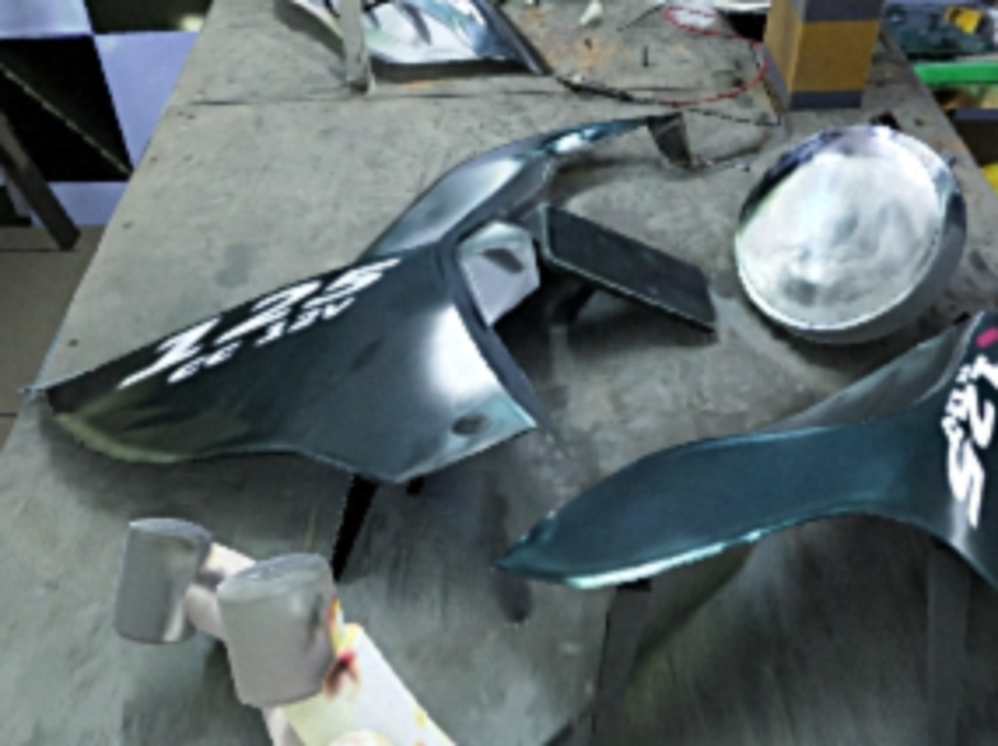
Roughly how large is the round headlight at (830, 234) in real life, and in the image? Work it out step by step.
Physical span ≈ 16.2 cm
Edge pixels: (736, 234), (966, 234)
Span in pixels = 966 − 736 = 230 px
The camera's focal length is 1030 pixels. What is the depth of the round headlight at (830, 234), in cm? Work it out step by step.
Distance from the camera = focal length × physical span / span in pixels = 1030 × 16.2 / 230 = 72.5 cm
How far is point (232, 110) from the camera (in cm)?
111.7
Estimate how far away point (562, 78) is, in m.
1.078
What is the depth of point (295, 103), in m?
1.117
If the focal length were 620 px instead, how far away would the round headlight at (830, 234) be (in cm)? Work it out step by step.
Distance from the camera = focal length × physical span / span in pixels = 620 × 16.2 / 230 = 43.7 cm
